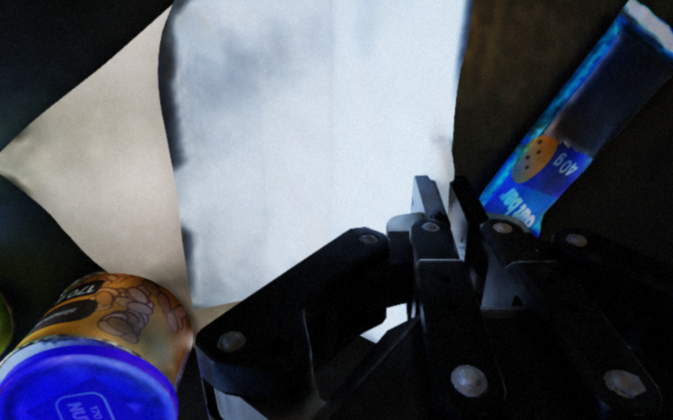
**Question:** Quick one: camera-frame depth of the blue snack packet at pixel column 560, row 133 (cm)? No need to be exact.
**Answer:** 24

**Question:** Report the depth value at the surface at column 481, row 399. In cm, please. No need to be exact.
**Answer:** 7

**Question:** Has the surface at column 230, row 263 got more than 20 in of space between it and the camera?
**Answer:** No

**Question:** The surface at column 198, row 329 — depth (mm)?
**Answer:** 284

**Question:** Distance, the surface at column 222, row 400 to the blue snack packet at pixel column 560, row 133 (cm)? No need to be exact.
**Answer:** 23

